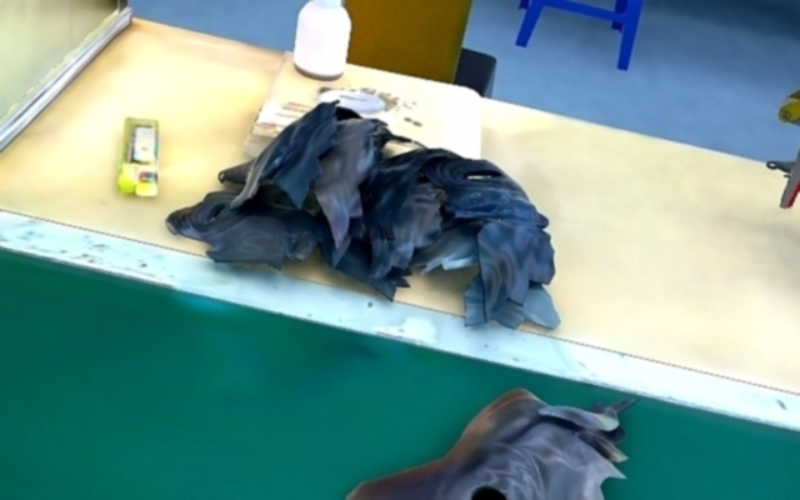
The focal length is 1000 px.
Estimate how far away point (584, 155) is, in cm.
84.8
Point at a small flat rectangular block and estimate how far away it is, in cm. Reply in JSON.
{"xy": [134, 138], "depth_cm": 71.0}
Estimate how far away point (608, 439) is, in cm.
54.3
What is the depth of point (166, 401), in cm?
52.6
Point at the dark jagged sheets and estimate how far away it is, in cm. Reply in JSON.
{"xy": [298, 176], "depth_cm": 62.4}
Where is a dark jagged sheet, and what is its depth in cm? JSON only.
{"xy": [519, 255], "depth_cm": 63.7}
